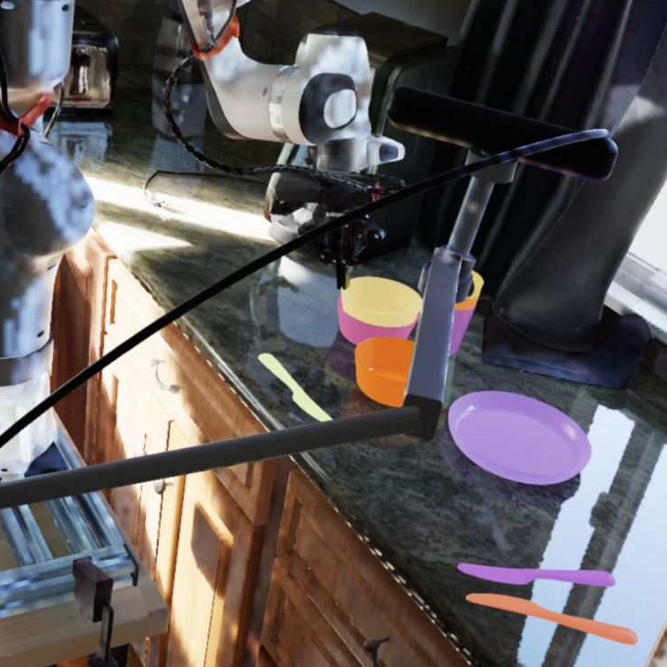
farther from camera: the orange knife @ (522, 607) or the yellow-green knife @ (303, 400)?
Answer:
the yellow-green knife
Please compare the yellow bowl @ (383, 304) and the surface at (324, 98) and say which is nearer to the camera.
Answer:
the surface at (324, 98)
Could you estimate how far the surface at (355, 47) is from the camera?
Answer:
around 128 cm
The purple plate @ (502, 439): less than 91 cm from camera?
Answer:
no
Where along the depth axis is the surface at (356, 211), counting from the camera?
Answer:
around 60 cm
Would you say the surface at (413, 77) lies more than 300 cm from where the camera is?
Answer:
no
